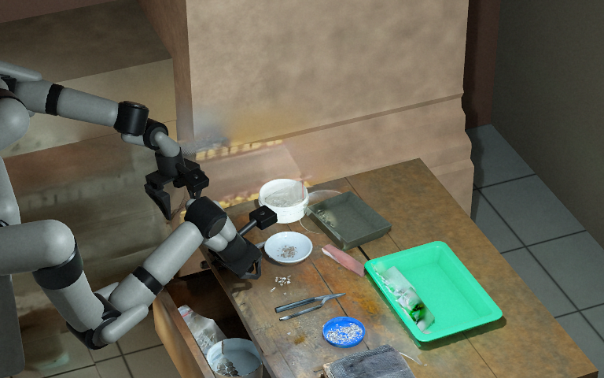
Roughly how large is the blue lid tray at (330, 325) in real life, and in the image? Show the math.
Real size ≈ 8.1 cm
Opposite edges: (323, 332), (364, 332)
Size in pixels = 364 - 323 = 41 px
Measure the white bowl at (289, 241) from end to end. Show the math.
Real size ≈ 10.0 cm
Opposite edges: (264, 248), (312, 248)
Size in pixels = 312 - 264 = 48 px
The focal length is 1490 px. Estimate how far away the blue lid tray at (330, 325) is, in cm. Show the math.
Depth = focal length · real size / size in pixels = 1490 · 8.1 / 41 = 294.4 cm
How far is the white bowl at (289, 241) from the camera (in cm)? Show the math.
Depth = focal length · real size / size in pixels = 1490 · 10.0 / 48 = 310.4 cm
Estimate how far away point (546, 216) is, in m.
4.598
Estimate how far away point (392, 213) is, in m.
3.240
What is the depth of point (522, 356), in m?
2.876
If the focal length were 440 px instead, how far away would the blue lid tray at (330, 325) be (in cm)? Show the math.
Depth = focal length · real size / size in pixels = 440 · 8.1 / 41 = 86.9 cm
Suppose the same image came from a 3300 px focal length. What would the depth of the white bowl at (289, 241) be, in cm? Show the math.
Depth = focal length · real size / size in pixels = 3300 · 10.0 / 48 = 687.5 cm
